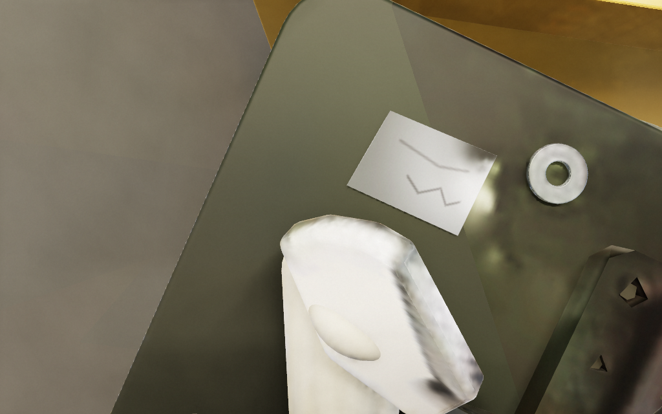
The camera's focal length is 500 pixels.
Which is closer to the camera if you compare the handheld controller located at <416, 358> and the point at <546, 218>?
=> Pretty sure it's the handheld controller located at <416, 358>.
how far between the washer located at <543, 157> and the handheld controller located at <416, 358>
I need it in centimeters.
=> They're about 9.2 cm apart.
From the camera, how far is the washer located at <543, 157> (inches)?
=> Approximately 6.4 in.
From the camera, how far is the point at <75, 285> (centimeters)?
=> Maybe 114.8 cm.
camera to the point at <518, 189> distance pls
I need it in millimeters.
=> It's 166 mm away.
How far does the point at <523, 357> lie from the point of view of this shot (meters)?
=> Depth: 0.169 m.
